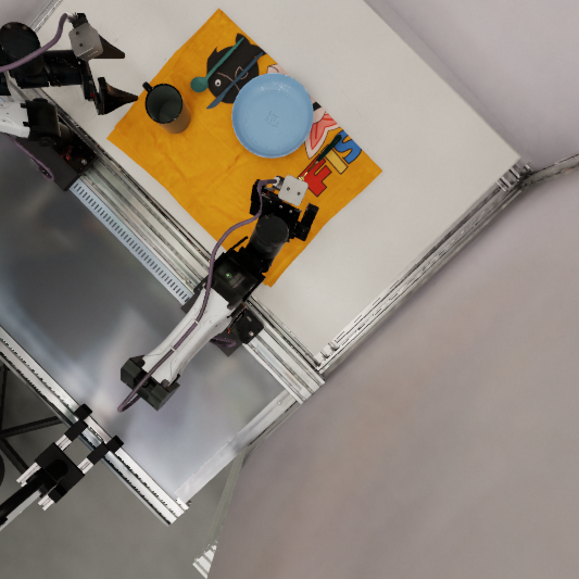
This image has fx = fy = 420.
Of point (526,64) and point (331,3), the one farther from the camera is point (331,3).
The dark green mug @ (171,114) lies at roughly 42 inches from the camera.
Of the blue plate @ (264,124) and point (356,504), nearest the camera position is point (356,504).
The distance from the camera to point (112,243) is 43 inches.
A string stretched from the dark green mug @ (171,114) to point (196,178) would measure 7 inches.
